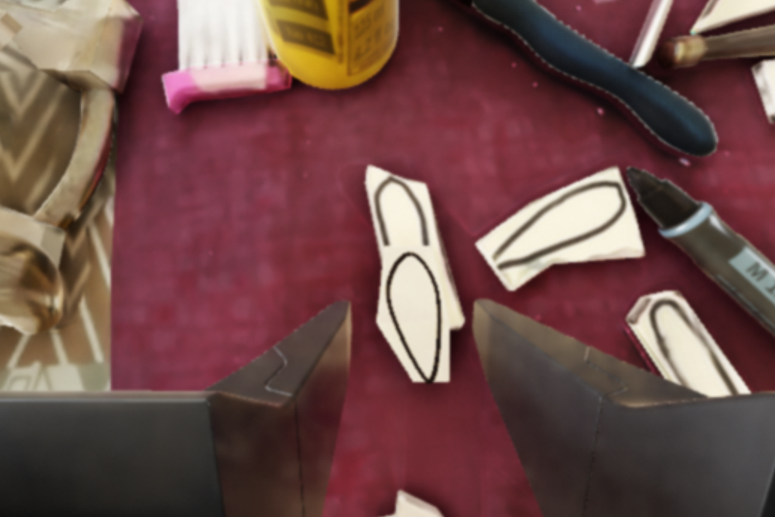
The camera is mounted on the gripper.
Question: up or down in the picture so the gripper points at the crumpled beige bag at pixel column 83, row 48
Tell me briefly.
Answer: Up, in the image.

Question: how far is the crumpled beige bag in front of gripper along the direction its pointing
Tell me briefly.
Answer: 3.6 centimetres forward.

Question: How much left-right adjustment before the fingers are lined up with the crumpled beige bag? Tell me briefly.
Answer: Approximately 11.1 centimetres to the left.

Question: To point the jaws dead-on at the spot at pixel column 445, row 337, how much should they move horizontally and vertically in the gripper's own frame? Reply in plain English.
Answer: 1.2 centimetres to the right and 1.3 centimetres down in the gripper's own frame.

